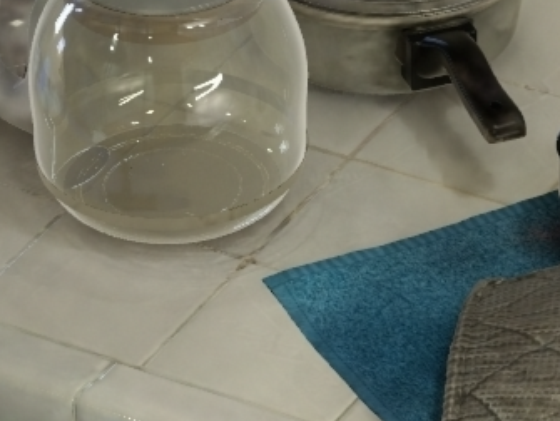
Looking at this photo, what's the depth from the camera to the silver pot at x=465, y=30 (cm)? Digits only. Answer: 248
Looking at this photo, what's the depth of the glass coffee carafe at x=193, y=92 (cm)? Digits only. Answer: 234
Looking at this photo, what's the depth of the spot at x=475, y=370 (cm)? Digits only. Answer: 226
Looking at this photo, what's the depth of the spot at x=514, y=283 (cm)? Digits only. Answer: 234
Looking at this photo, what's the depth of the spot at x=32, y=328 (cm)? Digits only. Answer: 235
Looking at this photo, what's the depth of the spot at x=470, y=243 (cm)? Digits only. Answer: 240
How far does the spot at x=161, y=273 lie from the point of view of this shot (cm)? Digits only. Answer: 239
